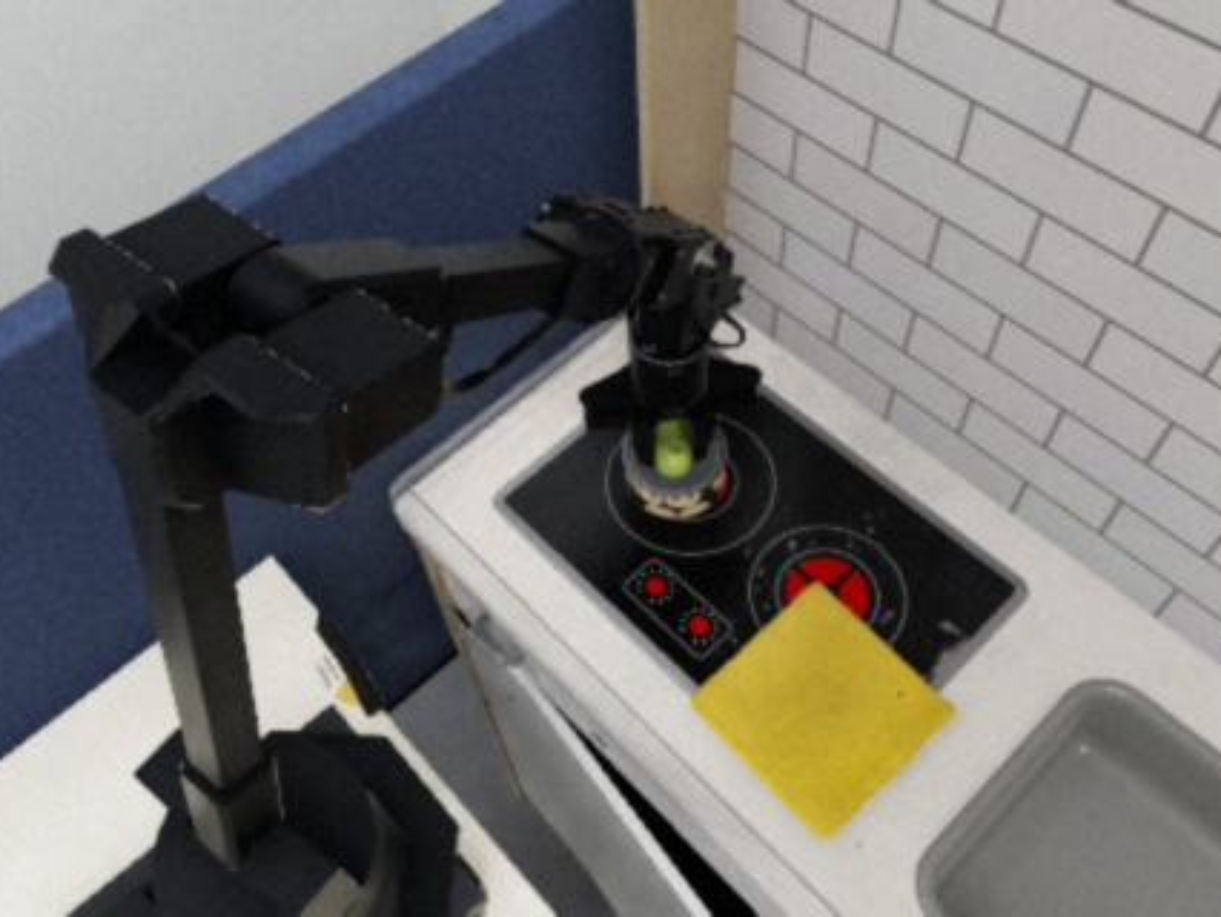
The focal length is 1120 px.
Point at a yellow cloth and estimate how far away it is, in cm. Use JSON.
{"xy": [783, 709], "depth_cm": 64.1}
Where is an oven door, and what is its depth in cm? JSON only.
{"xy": [528, 732], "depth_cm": 89.2}
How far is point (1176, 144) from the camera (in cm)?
46.2
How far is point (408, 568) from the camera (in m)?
0.88
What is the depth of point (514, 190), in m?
0.69
